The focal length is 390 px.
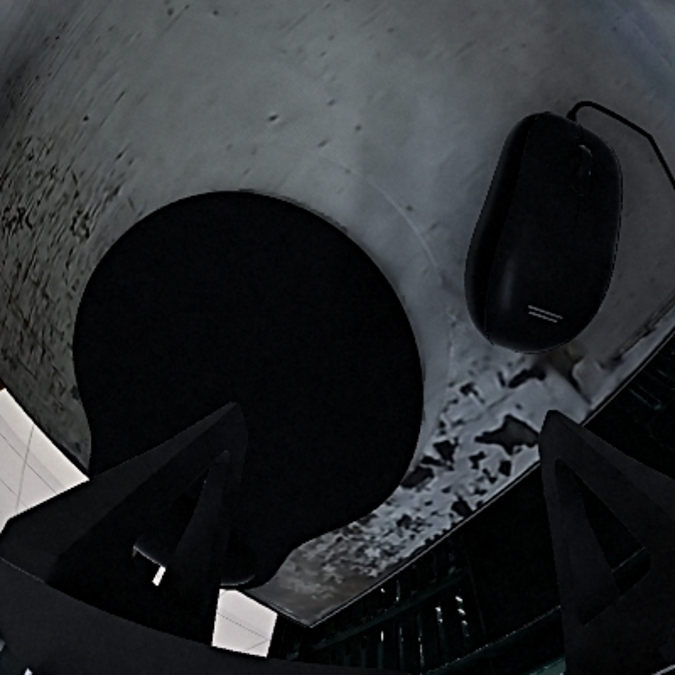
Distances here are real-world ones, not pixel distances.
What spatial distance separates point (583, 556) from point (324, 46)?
207 millimetres

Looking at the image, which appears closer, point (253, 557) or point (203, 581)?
point (203, 581)

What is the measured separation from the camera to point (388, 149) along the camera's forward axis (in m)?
0.14

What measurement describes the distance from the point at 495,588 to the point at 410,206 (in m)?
0.21

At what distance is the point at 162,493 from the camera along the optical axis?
71 millimetres

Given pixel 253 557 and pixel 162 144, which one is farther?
pixel 253 557

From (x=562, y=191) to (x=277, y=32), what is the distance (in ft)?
0.45

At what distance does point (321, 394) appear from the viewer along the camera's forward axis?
0.17 m

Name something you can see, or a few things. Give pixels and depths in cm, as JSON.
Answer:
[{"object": "black computer mouse", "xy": [530, 267], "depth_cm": 11.8}]

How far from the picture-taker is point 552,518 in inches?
3.48

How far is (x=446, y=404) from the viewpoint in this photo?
0.17 m

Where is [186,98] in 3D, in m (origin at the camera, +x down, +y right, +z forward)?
(-0.109, -0.073, 0.146)

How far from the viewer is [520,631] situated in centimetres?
12.9

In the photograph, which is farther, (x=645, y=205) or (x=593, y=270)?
(x=645, y=205)

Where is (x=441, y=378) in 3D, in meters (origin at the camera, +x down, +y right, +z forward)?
(0.019, 0.047, 0.170)

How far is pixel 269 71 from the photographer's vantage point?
0.14 meters

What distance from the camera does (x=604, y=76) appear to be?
121 millimetres

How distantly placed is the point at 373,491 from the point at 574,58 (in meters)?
0.24
